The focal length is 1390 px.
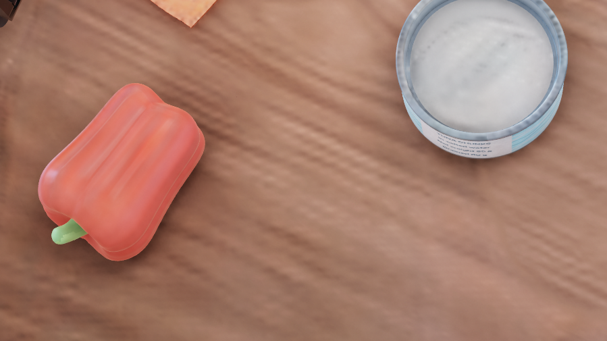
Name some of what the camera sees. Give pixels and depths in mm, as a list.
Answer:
- tuna fish can (508, 86): 534 mm
- red bell pepper (149, 166): 533 mm

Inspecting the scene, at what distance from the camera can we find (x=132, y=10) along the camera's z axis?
1.936 ft

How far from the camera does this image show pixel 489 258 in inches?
21.43

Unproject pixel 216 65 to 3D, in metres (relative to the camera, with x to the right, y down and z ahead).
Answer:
(-0.036, -0.044, 0.579)

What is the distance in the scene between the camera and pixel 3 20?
57.5 centimetres

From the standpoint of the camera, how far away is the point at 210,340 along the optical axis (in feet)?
1.812

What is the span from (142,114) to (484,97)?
13.2 centimetres

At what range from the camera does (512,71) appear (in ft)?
1.756

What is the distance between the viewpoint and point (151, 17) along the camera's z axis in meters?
0.588

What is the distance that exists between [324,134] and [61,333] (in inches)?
5.24

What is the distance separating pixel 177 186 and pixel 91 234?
0.041 meters

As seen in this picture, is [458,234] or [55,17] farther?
[55,17]

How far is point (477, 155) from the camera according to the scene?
0.548m

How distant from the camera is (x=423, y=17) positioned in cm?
54.5

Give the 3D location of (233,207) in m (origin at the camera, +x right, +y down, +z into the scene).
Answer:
(-0.028, 0.015, 0.564)

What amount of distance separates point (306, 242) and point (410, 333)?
0.055m

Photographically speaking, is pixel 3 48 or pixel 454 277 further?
pixel 3 48
